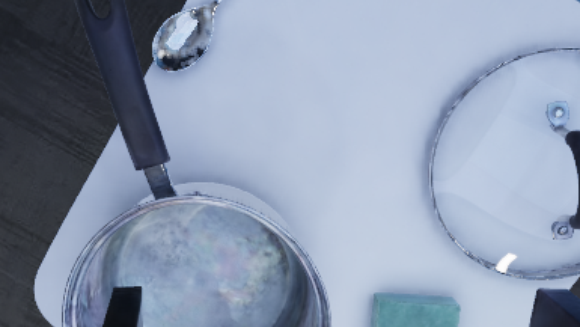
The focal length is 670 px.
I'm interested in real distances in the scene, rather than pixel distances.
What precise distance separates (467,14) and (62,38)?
0.77m

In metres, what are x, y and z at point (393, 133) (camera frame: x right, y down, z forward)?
(0.074, -0.021, 0.516)

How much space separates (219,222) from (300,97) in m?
0.11

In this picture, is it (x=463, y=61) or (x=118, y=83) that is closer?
(x=118, y=83)

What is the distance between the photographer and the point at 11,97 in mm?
1096

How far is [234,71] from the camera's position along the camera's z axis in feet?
1.64

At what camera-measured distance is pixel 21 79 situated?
109.2 centimetres

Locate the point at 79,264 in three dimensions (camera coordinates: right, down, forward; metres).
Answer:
(-0.135, 0.065, 0.417)

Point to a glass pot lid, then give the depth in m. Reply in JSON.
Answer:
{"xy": [558, 134], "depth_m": 0.495}

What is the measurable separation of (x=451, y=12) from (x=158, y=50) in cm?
20.7

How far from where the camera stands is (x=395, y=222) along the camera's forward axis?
528 mm

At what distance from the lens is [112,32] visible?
372 mm

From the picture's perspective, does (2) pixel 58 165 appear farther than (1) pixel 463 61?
Yes

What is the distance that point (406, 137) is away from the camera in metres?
0.52

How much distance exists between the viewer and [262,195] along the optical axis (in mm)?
519

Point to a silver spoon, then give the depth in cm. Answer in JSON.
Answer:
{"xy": [189, 41], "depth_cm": 49.2}

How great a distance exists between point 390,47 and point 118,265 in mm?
261

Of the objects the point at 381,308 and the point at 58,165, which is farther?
the point at 58,165

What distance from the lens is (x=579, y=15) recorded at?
20.07 inches
